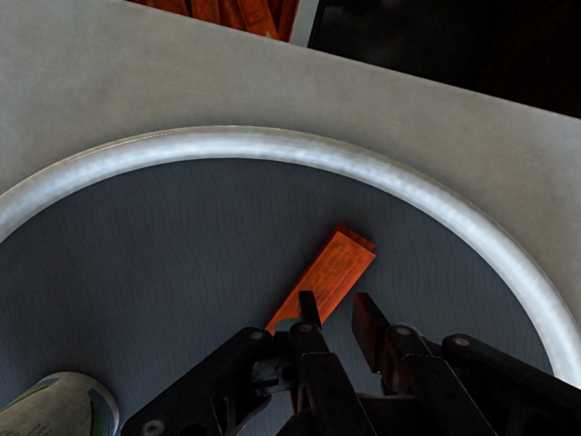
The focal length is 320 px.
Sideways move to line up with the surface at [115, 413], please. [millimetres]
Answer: Left by 129 millimetres.
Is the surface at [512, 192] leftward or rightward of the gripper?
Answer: Right.
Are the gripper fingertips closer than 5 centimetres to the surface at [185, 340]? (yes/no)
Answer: No.
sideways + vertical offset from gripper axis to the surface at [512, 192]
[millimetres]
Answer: Right by 114 millimetres / up by 57 millimetres.
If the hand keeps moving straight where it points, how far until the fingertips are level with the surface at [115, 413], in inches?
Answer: ~0.6 inches.
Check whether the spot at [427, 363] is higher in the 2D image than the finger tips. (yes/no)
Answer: No.
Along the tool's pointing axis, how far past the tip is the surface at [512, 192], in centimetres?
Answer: ~4.1 centimetres.
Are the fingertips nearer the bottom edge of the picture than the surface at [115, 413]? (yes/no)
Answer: No.
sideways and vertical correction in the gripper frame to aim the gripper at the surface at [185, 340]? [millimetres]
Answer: Left by 84 millimetres / down by 31 millimetres.
